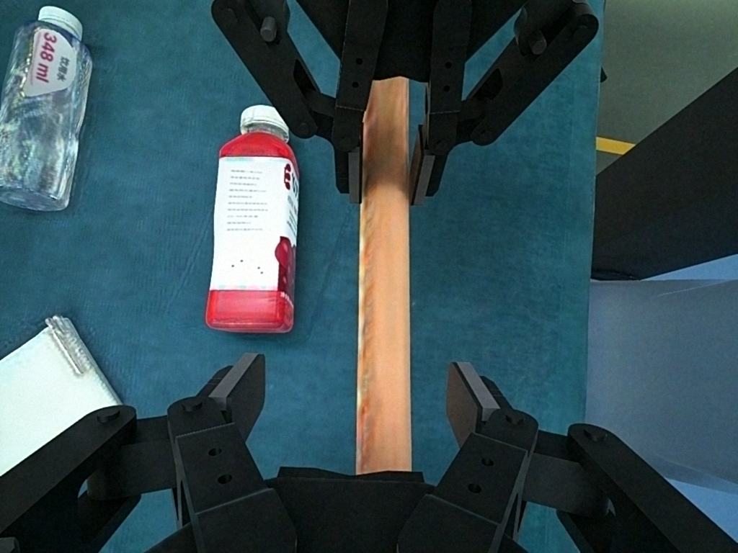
| the red juice bottle near 253,258 real width | 2.6 inches |
